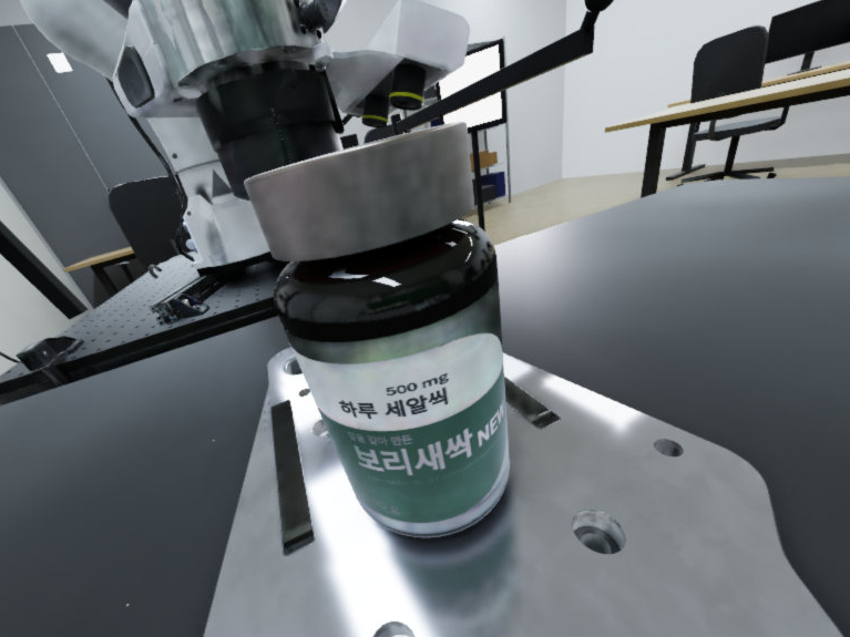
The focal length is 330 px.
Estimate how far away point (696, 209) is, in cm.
40.2
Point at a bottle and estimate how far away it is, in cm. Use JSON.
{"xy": [438, 397], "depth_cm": 8.1}
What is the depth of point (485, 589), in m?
0.096
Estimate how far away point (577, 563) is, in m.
0.097
